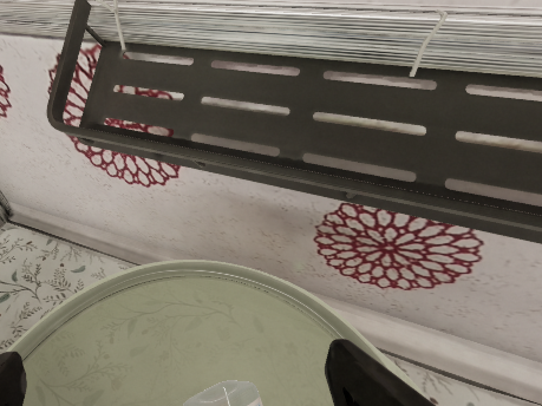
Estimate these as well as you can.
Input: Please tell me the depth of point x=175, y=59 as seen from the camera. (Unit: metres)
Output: 0.296 m
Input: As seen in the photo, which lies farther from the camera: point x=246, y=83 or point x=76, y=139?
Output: Point x=76, y=139
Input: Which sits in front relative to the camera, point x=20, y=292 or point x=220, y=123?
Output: Point x=220, y=123
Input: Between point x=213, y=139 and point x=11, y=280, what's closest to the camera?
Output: Point x=213, y=139
